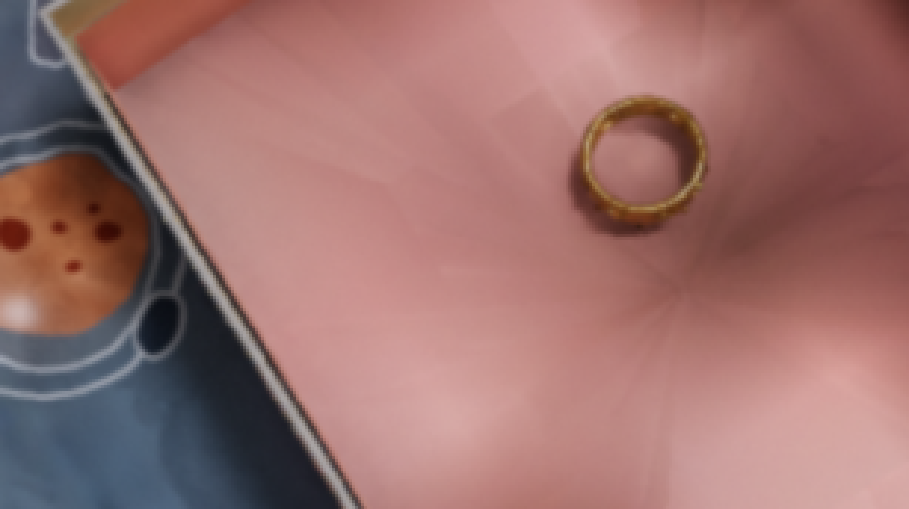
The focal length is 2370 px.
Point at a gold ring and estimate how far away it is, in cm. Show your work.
Position in the image: (664, 105)
Edge pixels: (643, 95), (643, 224)
Apparent size = 224 - 95 = 129 px
Real size ≈ 2.4 cm
Distance = focal length × real size / apparent size = 2370 × 2.4 / 129 = 44.1 cm
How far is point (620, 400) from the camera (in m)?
0.451
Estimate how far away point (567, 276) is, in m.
0.457
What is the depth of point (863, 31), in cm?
45.3
